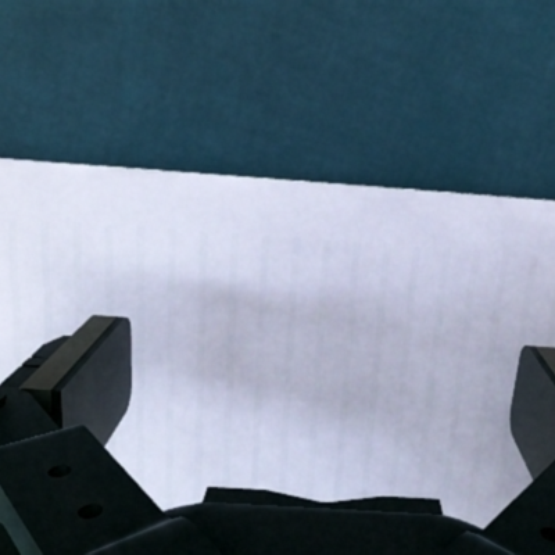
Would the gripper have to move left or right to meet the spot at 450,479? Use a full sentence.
Relative to my fingers, the spot at 450,479 is on my right.

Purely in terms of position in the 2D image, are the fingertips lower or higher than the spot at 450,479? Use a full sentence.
The fingertips are higher in the 2D image.

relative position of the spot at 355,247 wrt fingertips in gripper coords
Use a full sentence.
Relative to the jaws and in their own frame, the spot at 355,247 is 7 mm to the right, 19 mm up and 29 mm forward.

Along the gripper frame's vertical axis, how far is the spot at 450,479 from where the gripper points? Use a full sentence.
In the end effector frame, the vertical misalignment between the approach axis and the spot at 450,479 is 51 mm down.

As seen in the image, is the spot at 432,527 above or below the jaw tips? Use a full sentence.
In the image, the spot at 432,527 is below the jaw tips.

